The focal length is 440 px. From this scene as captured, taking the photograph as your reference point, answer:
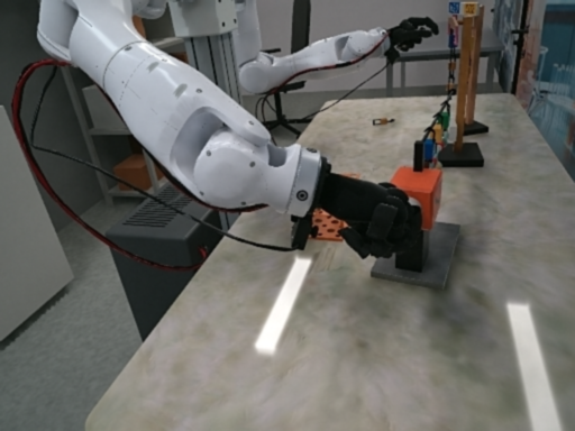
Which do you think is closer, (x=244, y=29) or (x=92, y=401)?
(x=244, y=29)

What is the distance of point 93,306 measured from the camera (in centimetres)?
199.0

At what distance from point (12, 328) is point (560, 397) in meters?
1.99

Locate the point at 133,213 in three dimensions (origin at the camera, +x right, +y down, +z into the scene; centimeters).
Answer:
(-46.0, -0.5, 129.9)

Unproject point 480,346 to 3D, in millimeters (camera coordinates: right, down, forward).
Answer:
(264, 179, 598)

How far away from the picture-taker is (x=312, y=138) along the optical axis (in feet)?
4.77

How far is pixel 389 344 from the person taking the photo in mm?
619

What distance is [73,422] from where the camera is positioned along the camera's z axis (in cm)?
144.6

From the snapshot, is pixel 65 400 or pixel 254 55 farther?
pixel 65 400

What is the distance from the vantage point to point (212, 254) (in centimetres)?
88.1

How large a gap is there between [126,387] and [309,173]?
39.6cm

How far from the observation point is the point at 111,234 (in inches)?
47.52

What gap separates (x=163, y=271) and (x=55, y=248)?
3.565 feet

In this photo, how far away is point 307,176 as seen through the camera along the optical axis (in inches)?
18.46

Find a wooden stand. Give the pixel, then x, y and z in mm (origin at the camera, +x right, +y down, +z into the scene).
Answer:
[458, 152], at (454, -168, 1156)

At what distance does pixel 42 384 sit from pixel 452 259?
1558mm

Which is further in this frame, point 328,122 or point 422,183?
point 328,122

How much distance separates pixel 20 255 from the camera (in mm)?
1848
